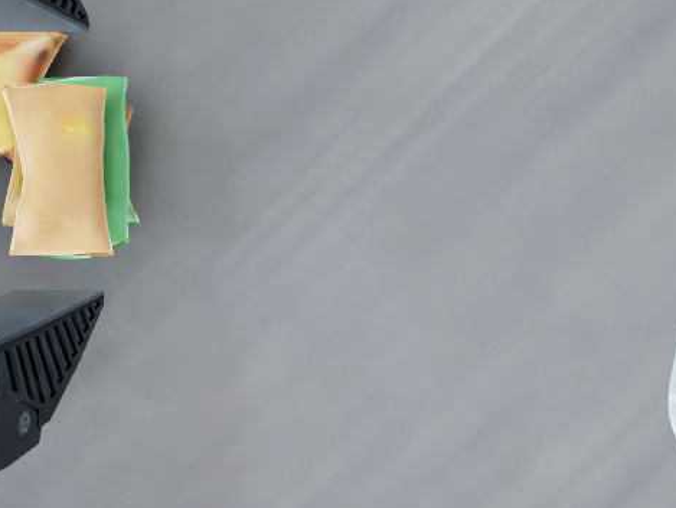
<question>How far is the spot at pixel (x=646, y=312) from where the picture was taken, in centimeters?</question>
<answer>31.3</answer>
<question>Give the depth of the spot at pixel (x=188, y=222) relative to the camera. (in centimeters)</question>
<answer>26.8</answer>
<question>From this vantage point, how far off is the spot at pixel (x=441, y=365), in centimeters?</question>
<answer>29.8</answer>
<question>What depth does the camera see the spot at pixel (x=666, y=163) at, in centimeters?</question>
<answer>30.3</answer>
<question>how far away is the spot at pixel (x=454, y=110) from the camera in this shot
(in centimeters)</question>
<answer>28.1</answer>
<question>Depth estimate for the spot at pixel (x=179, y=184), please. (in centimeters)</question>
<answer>26.5</answer>
